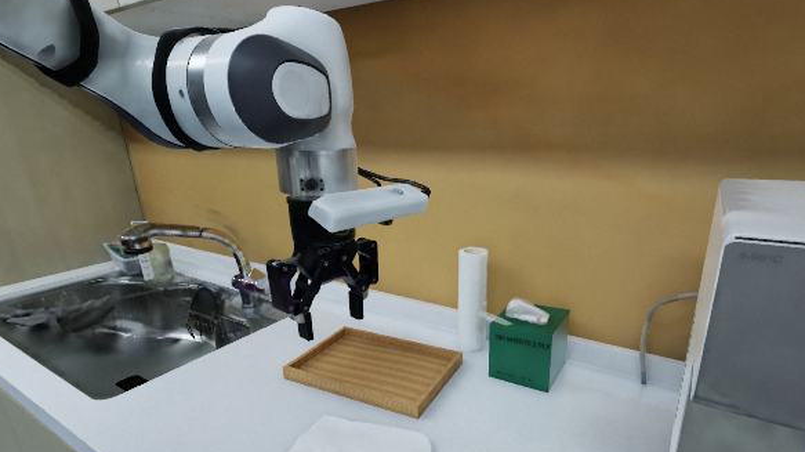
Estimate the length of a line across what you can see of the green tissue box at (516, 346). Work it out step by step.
Actual size ≈ 15.2 cm
Edges: (488, 344), (565, 350)
Size in the image = √((565 − 488)² + (350 − 344)²) = 77 px
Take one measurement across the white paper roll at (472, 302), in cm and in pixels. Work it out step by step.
Actual size ≈ 22.0 cm
Edges: (472, 352), (473, 247)
Size in the image = √((473 − 472)² + (352 − 247)²) = 105 px
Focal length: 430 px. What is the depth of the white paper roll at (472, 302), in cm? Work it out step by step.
Depth = focal length × actual size / size in the image = 430 × 22.0 / 105 = 90.1 cm
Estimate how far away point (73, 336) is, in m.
1.400
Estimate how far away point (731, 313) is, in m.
0.295
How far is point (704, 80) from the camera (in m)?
0.643
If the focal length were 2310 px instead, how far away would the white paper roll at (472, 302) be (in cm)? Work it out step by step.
Depth = focal length × actual size / size in the image = 2310 × 22.0 / 105 = 484.0 cm
